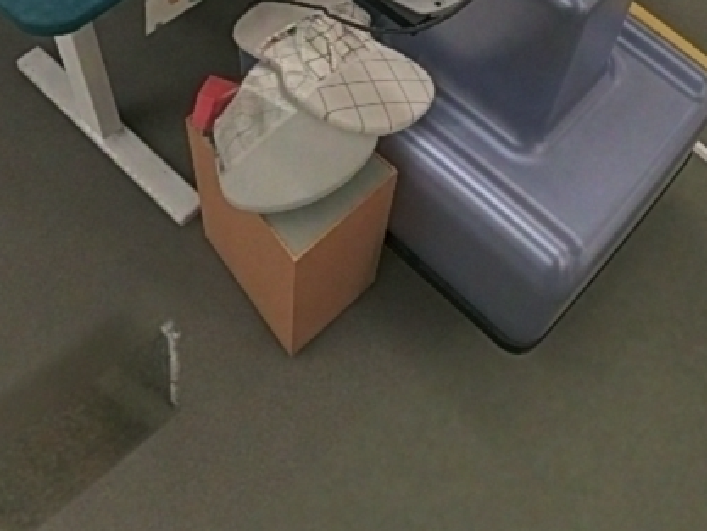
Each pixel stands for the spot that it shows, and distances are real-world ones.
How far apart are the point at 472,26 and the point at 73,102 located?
93.1 centimetres

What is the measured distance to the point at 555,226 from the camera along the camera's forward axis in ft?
4.029

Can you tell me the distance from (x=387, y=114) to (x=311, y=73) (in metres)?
0.128

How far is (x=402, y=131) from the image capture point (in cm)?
126.9

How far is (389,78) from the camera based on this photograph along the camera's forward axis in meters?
1.238

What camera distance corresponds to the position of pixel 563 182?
50.06 inches

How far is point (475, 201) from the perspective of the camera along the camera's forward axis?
1.229 meters

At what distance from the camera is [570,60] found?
1.127 metres

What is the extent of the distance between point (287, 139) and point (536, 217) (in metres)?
0.387

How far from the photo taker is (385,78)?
1235 millimetres

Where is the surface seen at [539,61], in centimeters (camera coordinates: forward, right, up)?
(114.2, 27.3, 28.2)

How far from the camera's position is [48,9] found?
35.76 inches

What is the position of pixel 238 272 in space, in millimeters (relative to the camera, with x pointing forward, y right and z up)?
(1521, -213, -13)

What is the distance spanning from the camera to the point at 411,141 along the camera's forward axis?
1.263 metres

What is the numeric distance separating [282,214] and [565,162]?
1.514 feet

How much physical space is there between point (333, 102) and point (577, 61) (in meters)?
0.366

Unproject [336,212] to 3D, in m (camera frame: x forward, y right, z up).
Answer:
(1.205, -0.025, 0.076)
